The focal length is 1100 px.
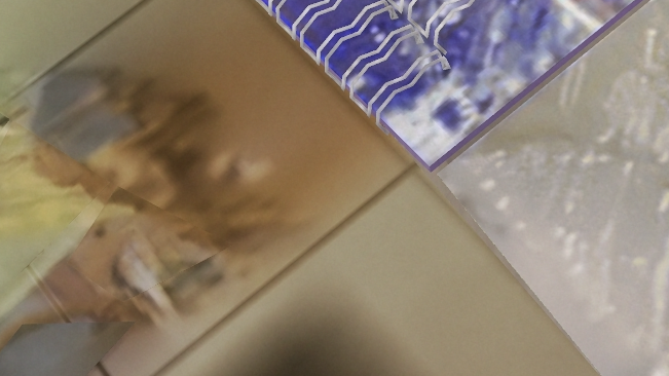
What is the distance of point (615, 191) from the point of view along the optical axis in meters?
0.209

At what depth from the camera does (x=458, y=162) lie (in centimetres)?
21.7

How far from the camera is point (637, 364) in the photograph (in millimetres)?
195

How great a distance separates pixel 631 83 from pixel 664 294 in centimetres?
4.4

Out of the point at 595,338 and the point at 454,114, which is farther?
the point at 454,114

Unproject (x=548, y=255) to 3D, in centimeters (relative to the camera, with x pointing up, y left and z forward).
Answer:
(-1.3, -4.0, 20.6)

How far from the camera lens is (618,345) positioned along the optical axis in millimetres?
197

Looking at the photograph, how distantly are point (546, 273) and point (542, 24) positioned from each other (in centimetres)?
5.4

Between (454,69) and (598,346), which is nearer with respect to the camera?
(598,346)

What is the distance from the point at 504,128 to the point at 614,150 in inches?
0.86

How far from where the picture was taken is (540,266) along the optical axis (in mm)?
205

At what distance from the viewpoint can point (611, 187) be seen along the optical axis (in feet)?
0.687

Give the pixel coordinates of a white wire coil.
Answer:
[318, 58]

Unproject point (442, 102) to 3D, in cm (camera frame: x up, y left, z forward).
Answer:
(1.7, -2.2, 22.2)

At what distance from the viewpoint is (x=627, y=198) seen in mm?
208

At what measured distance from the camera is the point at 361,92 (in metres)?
0.225

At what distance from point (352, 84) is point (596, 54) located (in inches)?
1.97

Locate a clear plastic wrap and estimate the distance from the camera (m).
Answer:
[632, 246], 0.204 m
